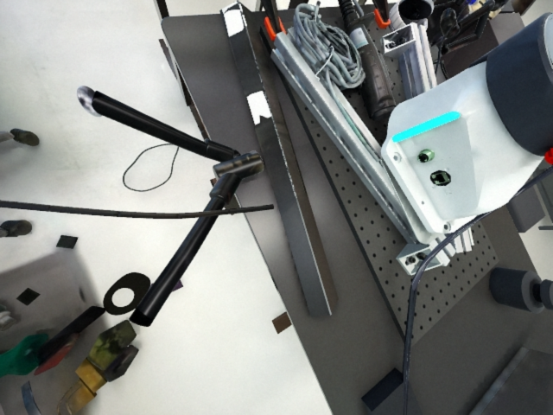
From the lens, the spot at pixel x=441, y=305 is about 33.6 cm away.
The dark grey stepped cylinder at x=506, y=288 lies at roughly 36.9 cm from the camera.
In camera coordinates, the spot at pixel x=381, y=111 has a depth of 32.5 cm.
When the spot at pixel x=276, y=98 and the spot at pixel x=171, y=285 are compared by camera distance, the farther is the spot at pixel x=276, y=98.
The camera is separated from the long dark grey bar at x=295, y=216 by 27.6 cm.
Subtracting the depth of the spot at pixel x=114, y=215 from that of the spot at pixel x=96, y=360 gives 59.0 cm.
